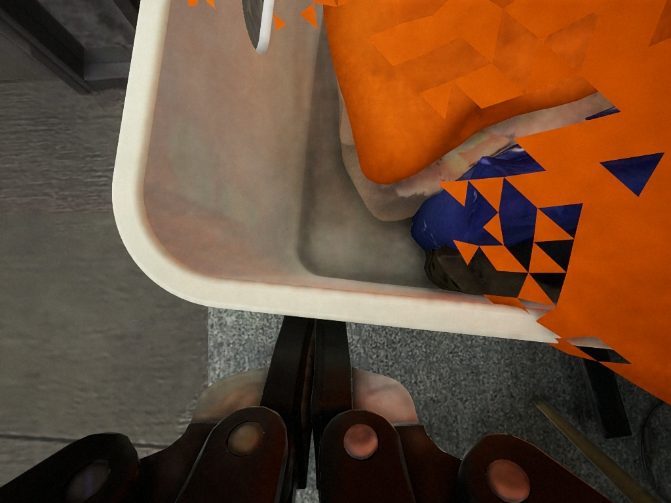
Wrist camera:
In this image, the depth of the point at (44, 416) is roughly thirty-three inches.
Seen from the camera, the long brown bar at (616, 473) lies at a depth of twenty-three inches.
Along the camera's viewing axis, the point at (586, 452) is twenty-six inches out.
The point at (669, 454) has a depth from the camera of thirty-three inches.
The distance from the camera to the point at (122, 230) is three inches.
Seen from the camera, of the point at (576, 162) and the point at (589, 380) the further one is the point at (589, 380).
